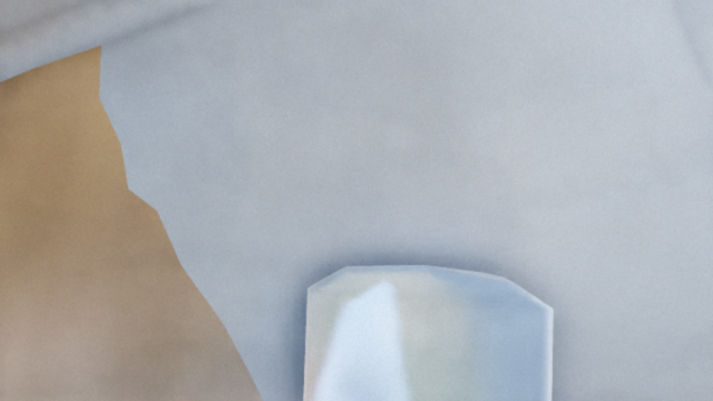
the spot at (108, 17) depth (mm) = 98
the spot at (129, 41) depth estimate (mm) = 102
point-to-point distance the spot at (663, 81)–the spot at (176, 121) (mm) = 135
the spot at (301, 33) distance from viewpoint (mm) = 104
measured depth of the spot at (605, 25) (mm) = 108
